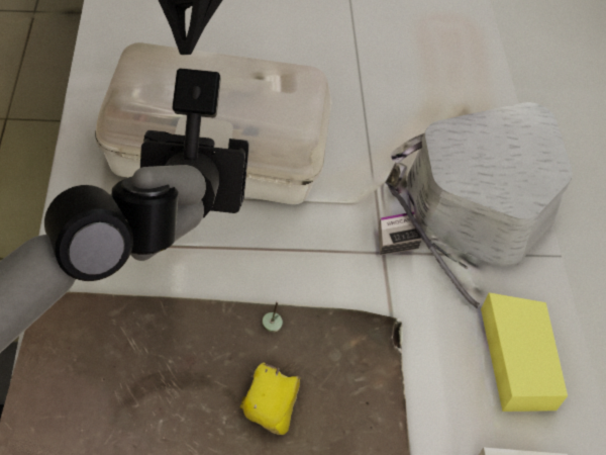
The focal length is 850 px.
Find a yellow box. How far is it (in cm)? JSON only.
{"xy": [531, 384], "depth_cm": 88.5}
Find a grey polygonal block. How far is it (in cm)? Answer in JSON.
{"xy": [508, 152], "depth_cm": 101.4}
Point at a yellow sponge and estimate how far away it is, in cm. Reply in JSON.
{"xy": [274, 416], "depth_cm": 87.5}
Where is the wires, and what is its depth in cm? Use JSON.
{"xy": [414, 223], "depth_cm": 102.6}
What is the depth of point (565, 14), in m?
1.32
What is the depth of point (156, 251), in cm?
73.0
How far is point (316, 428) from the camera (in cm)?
89.1
